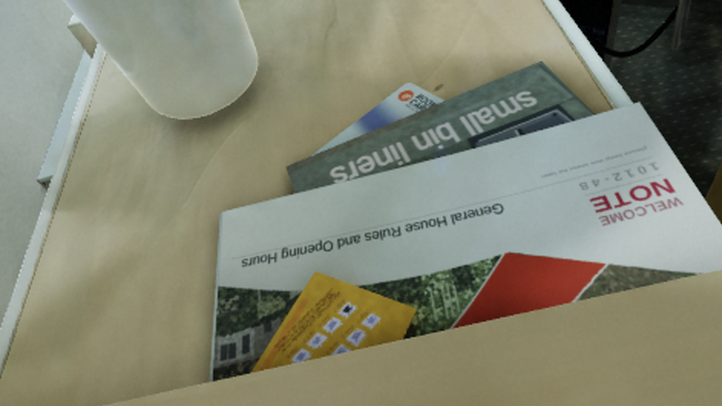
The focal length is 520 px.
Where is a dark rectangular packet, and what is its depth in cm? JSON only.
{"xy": [469, 127], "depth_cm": 27.7}
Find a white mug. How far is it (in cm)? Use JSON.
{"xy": [149, 0], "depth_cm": 26.9}
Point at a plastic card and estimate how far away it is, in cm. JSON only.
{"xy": [385, 115], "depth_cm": 30.2}
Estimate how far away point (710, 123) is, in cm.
111.0
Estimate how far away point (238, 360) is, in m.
0.22
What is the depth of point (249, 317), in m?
0.23
